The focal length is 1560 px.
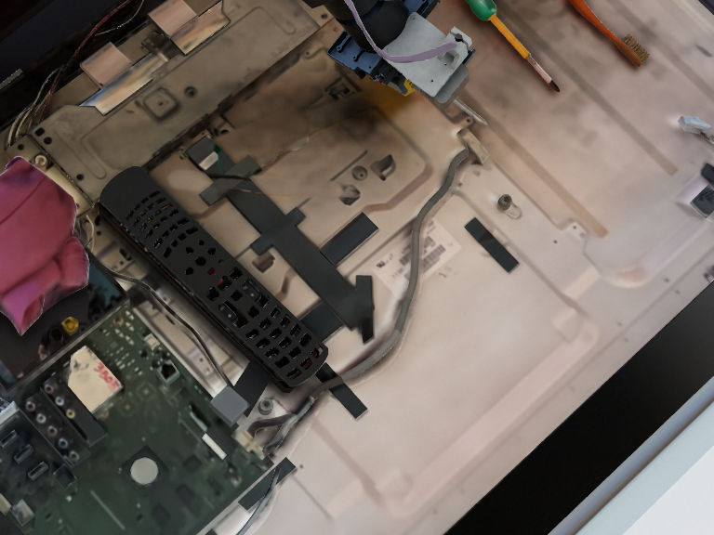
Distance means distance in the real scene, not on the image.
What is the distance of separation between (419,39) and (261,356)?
1.058ft

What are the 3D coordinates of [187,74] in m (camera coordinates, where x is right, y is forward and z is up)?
(-0.164, 1.508, 0.187)

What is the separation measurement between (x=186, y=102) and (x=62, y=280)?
22.4 centimetres

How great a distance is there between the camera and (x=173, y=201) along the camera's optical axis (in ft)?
4.717

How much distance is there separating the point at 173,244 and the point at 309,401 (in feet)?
0.629

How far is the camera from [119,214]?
142.6 centimetres

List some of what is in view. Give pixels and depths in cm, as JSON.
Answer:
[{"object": "long black bar", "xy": [103, 210], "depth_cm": 144.2}, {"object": "green-handled screwdriver", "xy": [487, 9], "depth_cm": 156.8}, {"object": "metal plate", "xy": [148, 115], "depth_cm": 148.8}]

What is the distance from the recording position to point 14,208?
1387 mm

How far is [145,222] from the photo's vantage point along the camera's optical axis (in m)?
1.426

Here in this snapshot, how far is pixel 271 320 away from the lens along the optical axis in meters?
1.412

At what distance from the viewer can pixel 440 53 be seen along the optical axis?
1362 mm

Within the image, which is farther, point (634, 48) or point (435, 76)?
point (634, 48)

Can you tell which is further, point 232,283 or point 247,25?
point 247,25

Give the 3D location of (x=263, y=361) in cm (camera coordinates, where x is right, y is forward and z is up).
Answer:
(-8.4, 140.7, -8.5)

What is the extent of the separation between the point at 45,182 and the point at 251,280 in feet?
0.676

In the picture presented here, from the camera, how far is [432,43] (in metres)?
1.419

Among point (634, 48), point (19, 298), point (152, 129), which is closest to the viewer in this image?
point (19, 298)

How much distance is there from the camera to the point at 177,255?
141.9 cm
